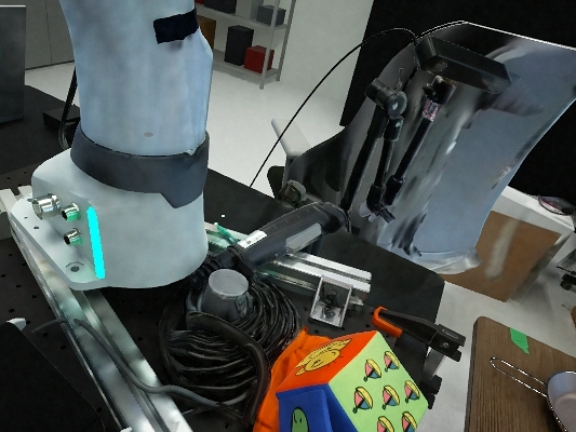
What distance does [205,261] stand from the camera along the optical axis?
0.529 m

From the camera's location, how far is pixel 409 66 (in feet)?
2.221

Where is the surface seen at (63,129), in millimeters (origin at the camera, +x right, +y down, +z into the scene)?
(-224, -87, 394)

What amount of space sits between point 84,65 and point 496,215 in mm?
1701

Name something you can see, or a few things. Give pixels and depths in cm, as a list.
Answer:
- bar clamp (446,337): 46.5 cm
- silver pan (573,394): 53.6 cm
- coiled black cable (255,377): 38.3 cm

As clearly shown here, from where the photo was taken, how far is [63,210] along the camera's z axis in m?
0.368

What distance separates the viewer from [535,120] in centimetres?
79.7

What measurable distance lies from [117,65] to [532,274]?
195.0 cm

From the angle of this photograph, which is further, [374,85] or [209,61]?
[374,85]

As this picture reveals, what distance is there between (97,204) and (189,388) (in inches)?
7.32

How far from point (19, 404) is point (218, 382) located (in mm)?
159

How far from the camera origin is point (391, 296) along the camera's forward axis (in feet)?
1.882

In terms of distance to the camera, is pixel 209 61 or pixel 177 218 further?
pixel 177 218

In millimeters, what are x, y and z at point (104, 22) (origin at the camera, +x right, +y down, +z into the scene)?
(-122, -129, 263)

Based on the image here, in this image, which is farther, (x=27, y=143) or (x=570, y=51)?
(x=27, y=143)

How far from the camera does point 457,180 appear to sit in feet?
2.842

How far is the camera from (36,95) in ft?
2.884

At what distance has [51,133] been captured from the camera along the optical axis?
2.475ft
